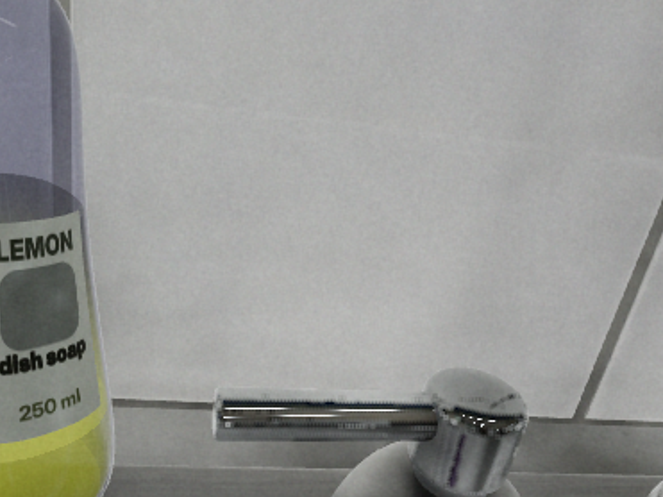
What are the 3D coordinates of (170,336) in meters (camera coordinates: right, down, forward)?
(-0.056, 0.031, 0.211)

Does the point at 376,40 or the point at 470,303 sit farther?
the point at 470,303

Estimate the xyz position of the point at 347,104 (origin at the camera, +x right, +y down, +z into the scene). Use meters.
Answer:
(0.004, -0.043, 0.192)

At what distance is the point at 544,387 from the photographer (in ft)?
0.822

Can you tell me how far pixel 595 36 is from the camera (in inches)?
7.83

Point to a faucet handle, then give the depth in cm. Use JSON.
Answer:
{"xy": [465, 422], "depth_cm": 13.2}

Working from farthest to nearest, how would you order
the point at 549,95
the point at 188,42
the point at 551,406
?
the point at 551,406
the point at 549,95
the point at 188,42

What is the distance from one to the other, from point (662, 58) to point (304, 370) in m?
0.154

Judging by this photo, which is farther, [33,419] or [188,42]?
[188,42]

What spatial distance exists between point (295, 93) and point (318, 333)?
0.084 meters

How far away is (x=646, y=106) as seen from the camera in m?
0.211

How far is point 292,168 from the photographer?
19.6 cm

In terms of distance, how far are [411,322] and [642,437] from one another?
117 millimetres

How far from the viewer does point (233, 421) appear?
0.123m

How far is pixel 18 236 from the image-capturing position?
0.127 meters

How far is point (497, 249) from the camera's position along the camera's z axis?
222 millimetres

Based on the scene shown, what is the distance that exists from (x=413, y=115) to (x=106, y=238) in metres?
0.104

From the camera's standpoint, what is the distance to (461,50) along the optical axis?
0.631 ft
